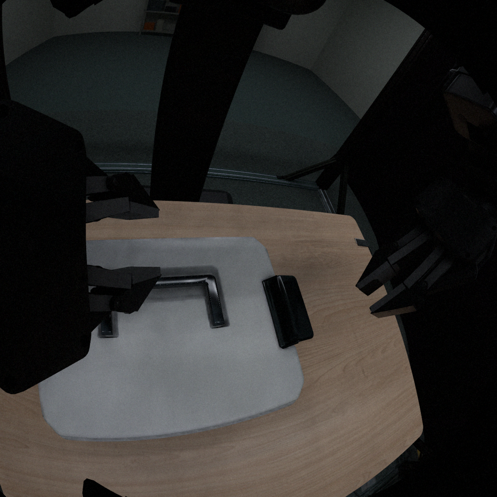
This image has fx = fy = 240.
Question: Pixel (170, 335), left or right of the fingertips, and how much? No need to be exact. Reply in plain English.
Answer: The left/right gap between the gripper fingers and pixel (170, 335) measures 0.01 m to the right.

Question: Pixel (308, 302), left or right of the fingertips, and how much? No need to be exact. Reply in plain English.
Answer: The left/right gap between the gripper fingers and pixel (308, 302) measures 0.16 m to the right.

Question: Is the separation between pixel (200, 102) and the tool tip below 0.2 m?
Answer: No

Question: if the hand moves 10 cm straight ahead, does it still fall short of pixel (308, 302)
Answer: Yes

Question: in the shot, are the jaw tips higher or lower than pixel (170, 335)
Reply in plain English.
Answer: The jaw tips are higher in the shot.

